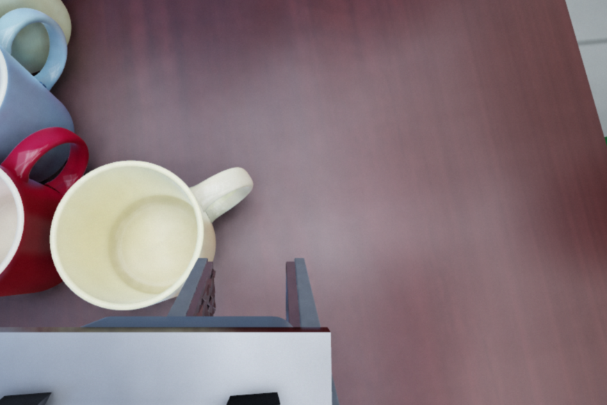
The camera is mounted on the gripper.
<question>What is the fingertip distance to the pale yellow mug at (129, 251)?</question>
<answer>7.4 inches.</answer>
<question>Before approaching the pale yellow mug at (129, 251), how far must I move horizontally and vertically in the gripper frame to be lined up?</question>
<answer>Left 4.0 inches and down 2.1 inches.</answer>
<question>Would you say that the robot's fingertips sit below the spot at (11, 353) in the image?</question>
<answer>No.</answer>
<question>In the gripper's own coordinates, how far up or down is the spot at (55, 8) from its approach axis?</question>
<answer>Up 4.8 inches.</answer>
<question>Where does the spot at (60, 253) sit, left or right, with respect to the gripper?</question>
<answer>Left.</answer>
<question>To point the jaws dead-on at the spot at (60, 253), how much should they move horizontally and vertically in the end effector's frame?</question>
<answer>Left 4.2 inches and down 0.7 inches.</answer>
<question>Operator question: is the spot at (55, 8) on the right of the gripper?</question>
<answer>No.</answer>
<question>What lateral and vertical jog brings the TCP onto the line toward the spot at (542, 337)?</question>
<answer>Right 8.7 inches and down 5.1 inches.</answer>
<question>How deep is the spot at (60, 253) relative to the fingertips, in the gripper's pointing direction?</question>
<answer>2.7 inches.</answer>
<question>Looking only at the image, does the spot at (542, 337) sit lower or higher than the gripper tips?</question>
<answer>Lower.</answer>
